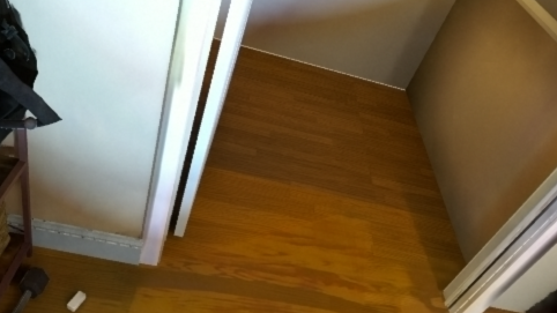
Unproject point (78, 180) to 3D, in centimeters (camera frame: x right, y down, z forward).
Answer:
(-62.2, 6.9, 142.0)

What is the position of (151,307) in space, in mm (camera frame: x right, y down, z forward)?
(-433, 507, 1605)

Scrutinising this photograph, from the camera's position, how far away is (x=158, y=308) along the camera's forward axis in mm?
1609

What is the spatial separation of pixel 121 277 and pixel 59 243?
9.63 inches

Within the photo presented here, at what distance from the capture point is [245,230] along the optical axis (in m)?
1.948

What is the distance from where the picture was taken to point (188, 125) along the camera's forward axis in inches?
50.11

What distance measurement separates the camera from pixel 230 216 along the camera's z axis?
1.977 metres

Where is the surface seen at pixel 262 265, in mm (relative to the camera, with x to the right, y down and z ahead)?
(-64, 423, 1853)

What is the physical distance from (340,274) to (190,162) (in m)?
0.838

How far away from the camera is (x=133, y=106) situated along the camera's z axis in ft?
4.022

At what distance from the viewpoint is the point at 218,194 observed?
2.045 metres

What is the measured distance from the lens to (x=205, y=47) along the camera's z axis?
43.42 inches

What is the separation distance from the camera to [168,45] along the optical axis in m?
1.097

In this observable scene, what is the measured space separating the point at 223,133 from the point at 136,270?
878 mm

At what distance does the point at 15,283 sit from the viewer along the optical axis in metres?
1.531
